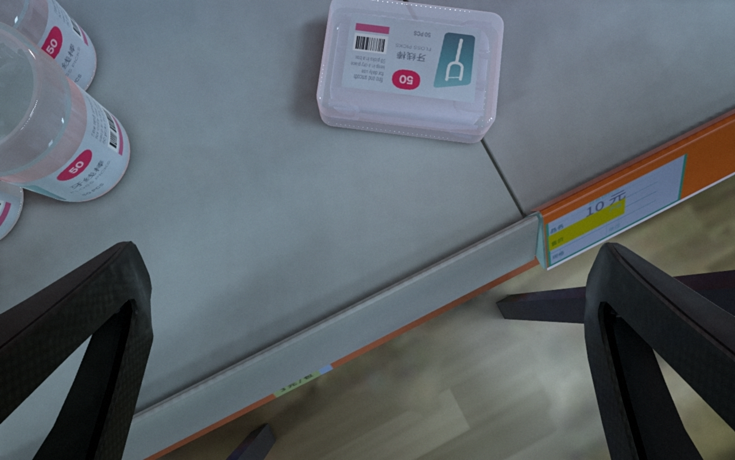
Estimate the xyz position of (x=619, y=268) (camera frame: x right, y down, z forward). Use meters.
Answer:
(0.048, 0.007, 0.095)

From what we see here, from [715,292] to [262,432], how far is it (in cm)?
87.4

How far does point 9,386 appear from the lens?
0.226 ft

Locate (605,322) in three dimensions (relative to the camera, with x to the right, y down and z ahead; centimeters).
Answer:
(4.9, 1.9, 10.4)

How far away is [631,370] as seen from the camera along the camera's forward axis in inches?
3.80

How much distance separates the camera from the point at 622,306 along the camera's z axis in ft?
0.305

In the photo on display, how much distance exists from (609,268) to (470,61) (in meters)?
0.154

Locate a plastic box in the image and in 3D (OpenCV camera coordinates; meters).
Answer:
(414, 49), at (0.021, -0.082, 0.229)

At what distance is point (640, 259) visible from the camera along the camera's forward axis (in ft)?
0.319

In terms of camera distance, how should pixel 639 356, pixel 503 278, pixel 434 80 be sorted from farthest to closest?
1. pixel 503 278
2. pixel 434 80
3. pixel 639 356

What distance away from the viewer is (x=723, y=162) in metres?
0.254

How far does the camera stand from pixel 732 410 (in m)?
0.067

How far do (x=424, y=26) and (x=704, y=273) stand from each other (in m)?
0.437

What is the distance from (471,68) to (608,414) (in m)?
0.169

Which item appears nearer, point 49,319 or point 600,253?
point 49,319

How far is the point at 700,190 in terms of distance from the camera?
0.853ft

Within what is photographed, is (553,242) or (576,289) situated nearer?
(553,242)

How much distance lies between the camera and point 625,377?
0.096 metres
